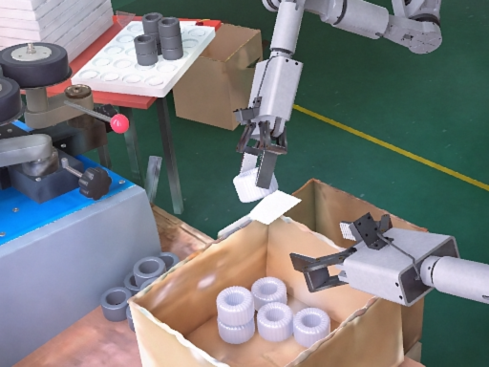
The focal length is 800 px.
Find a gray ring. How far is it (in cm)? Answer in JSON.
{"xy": [168, 43], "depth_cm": 223.2}
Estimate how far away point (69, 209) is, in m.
1.437
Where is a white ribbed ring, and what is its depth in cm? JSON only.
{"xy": [277, 324], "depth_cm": 138.8}
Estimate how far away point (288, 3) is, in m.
1.271
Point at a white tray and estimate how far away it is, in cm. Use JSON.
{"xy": [123, 74], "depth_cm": 222.1}
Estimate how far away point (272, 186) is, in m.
1.249
